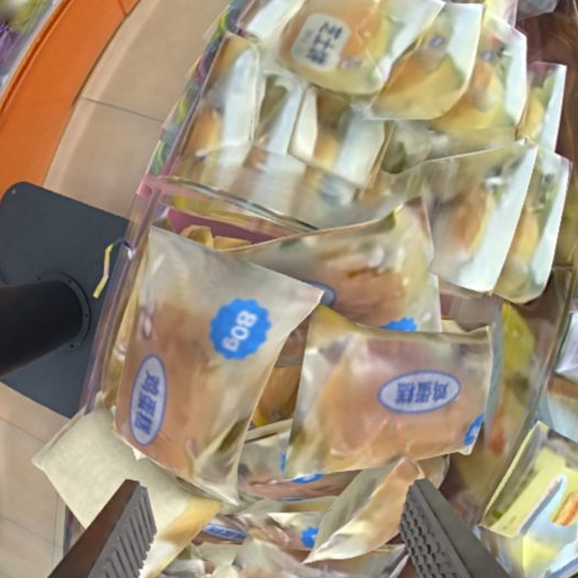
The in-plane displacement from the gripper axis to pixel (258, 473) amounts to 0.010 m left and 0.052 m down.
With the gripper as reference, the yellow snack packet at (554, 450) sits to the right.
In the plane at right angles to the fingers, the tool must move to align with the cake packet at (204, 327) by 0.032 m left and 0.049 m up.
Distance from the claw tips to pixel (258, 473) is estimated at 0.095 m.
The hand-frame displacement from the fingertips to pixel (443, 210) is 0.095 m right, 0.105 m up and 0.082 m forward.
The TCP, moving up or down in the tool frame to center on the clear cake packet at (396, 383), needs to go 0.018 m up.
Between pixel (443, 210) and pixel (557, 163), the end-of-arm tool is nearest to pixel (443, 210).
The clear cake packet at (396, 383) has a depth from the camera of 0.154 m.
